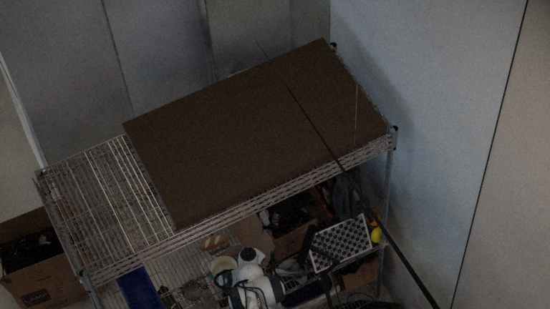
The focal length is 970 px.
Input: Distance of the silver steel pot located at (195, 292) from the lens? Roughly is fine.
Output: 447 centimetres.
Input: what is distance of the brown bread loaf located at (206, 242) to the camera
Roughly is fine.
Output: 455 centimetres.
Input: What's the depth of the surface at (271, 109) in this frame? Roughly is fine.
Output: 385 centimetres.
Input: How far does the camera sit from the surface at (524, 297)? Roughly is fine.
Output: 359 centimetres.
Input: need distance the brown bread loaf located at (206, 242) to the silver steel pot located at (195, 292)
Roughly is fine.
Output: 24 centimetres.
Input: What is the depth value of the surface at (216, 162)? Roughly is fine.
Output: 372 centimetres.
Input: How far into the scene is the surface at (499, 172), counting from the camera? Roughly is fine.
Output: 335 centimetres.
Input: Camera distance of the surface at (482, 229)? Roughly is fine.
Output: 369 centimetres.
